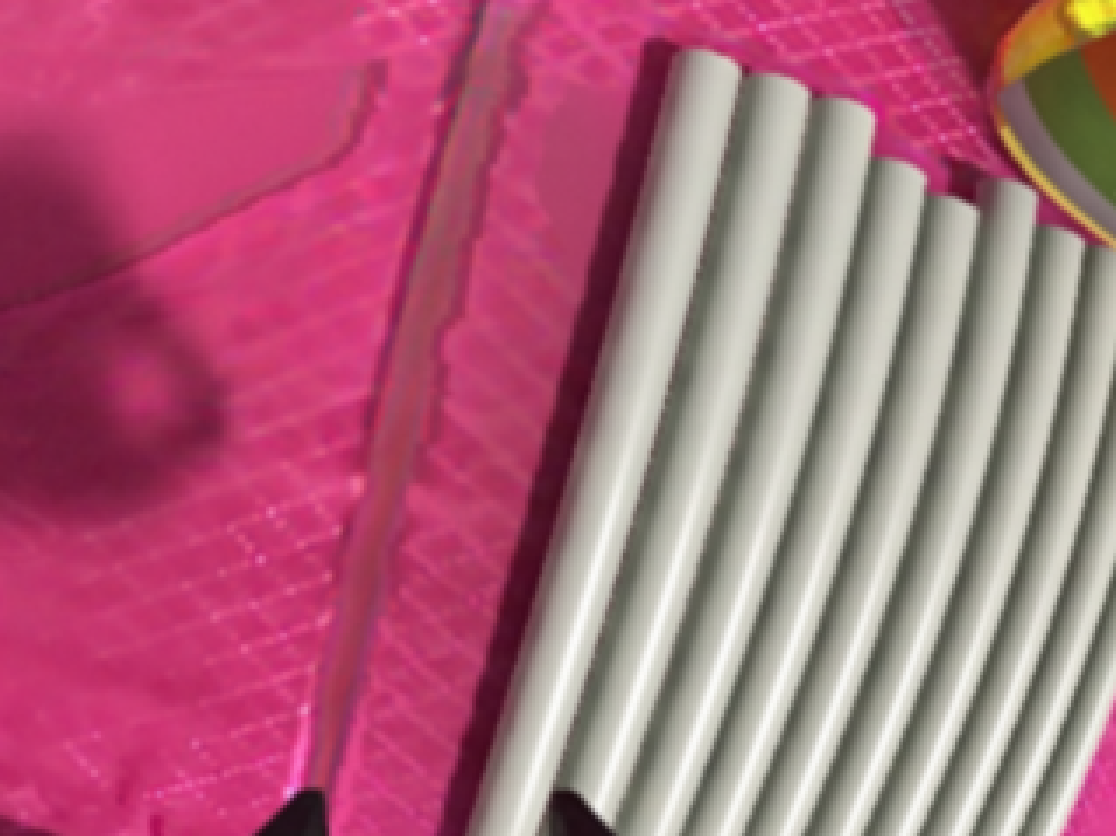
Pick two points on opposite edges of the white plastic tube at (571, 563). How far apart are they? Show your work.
Real size ~ 1.7 cm
Opposite edges: (545, 556), (614, 575)
Apparent size = sqrt((614 - 545)**2 + (575 - 556)**2) = 72 px
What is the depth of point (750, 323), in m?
0.192
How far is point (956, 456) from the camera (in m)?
0.195
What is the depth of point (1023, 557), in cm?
20.3
